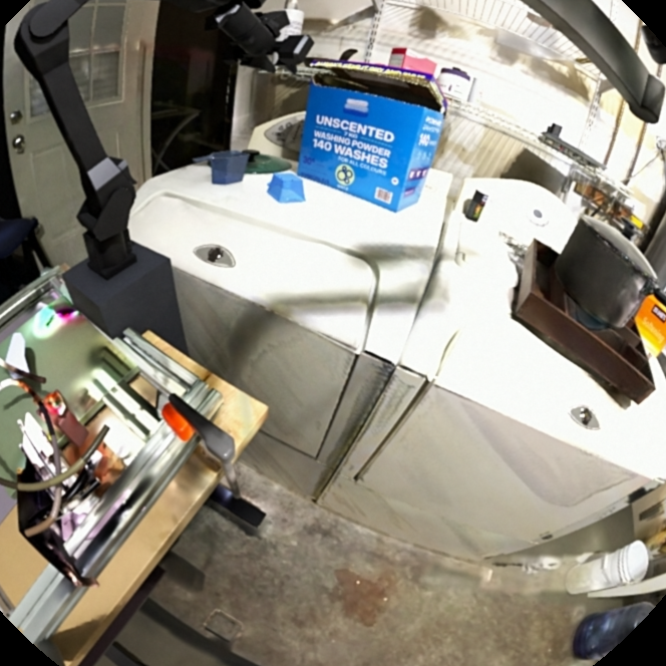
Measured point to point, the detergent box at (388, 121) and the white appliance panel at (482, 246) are 327 mm apart.
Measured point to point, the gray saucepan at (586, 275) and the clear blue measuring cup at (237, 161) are 708 mm apart.
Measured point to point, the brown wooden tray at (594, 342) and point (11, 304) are 1019 mm apart.
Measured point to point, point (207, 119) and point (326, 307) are 2310 mm apart.
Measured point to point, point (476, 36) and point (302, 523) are 1835 mm apart.
